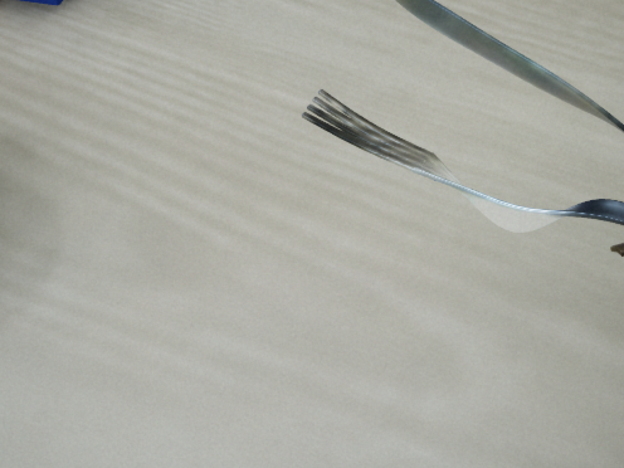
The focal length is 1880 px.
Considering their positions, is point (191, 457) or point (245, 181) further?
point (245, 181)

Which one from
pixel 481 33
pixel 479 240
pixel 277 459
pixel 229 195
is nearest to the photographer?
pixel 481 33

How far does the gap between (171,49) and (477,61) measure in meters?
0.126

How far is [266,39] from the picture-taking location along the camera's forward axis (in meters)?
0.734

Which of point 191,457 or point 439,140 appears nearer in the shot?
point 191,457

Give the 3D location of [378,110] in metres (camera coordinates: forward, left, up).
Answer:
(0.691, -0.024, 0.045)

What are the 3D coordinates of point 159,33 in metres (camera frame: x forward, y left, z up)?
(0.752, 0.061, 0.080)

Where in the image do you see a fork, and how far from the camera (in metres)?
[393, 152], 0.476 metres

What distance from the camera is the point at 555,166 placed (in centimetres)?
65.1

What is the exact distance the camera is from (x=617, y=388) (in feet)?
1.902

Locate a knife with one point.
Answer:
(513, 64)

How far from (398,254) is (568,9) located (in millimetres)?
130

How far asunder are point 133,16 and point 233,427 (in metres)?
0.223

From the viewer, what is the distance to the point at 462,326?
61.1cm

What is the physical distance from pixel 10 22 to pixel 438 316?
0.853 feet

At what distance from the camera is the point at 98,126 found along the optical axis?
72.2cm

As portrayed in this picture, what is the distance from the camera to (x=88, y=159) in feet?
2.330

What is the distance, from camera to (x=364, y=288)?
632 millimetres

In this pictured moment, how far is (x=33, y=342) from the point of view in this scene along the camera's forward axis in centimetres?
65.1
